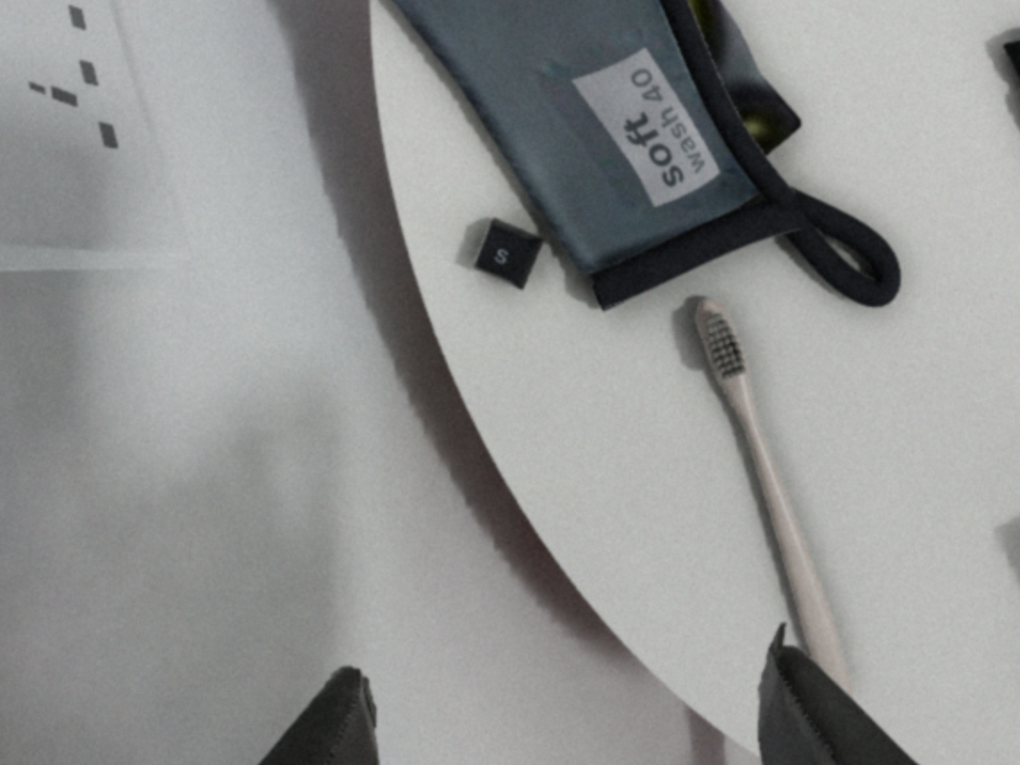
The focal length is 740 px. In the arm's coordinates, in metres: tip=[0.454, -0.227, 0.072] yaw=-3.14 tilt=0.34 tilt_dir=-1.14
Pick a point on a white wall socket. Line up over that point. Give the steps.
White wall socket: at (79, 138)
Where the gripper would land: (624, 417)
Gap right in the image ≈ -0.121 m
Gap up in the image ≈ 0.087 m
Image right, in the arm's axes = (cos(yaw), sin(yaw)) = (cos(-3.14), sin(-3.14)) = (-1.000, -0.002)
Image up, in the arm's axes = (-sin(yaw), cos(yaw)) = (0.002, -1.000)
Move = gap right × image right + gap up × image up = -0.121 × (-1.000, -0.002) + 0.087 × (0.002, -1.000) = (0.121, -0.087) m
Target = tip + move = (0.454, -0.227) + (0.121, -0.087) = (0.575, -0.314) m
Distance to move = √(0.121² + (-0.087)²) = 0.149 m
Lined up already (within 0.02 m)? 0.149 ≥ 0.02, so no
